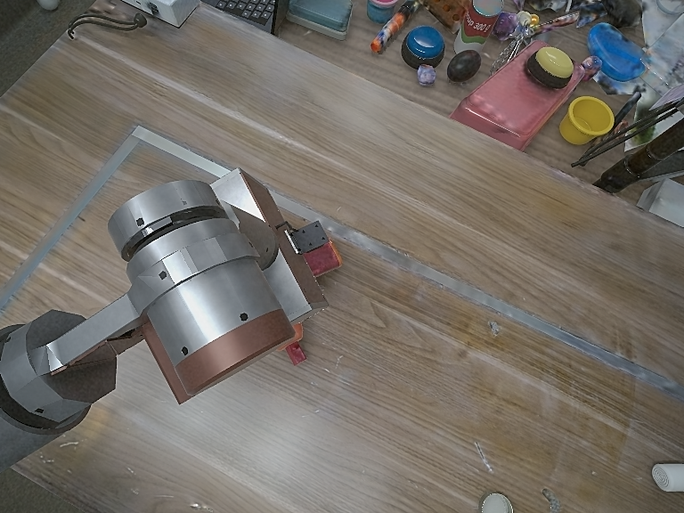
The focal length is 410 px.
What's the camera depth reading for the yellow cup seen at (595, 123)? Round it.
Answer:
0.80 metres.
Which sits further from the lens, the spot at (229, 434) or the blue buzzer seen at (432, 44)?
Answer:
The blue buzzer seen at (432, 44).
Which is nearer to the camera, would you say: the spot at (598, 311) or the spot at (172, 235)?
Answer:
The spot at (172, 235).
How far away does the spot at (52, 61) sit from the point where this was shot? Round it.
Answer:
0.67 metres.
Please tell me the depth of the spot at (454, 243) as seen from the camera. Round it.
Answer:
0.63 metres.
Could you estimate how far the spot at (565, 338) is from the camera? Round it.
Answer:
0.60 metres.
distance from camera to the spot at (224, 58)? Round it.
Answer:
0.70 metres.
